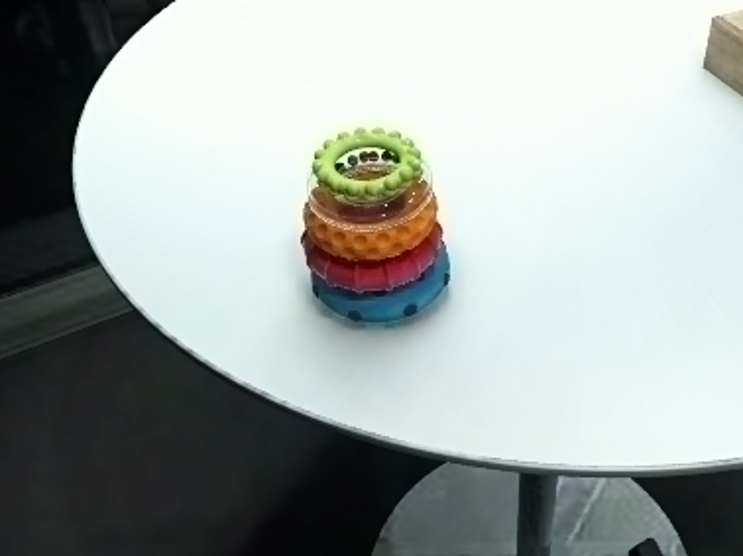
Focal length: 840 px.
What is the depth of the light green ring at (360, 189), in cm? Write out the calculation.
Actual size ≈ 6.7 cm
Edges: (312, 169), (420, 159)
Apparent size = √((420 − 312)² + (169 − 159)²) = 108 px
Depth = focal length × actual size ÷ apparent size = 840 × 6.7 ÷ 108 = 52.1 cm
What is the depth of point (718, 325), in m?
0.567
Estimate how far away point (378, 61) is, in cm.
83.6
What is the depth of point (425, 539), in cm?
158.7
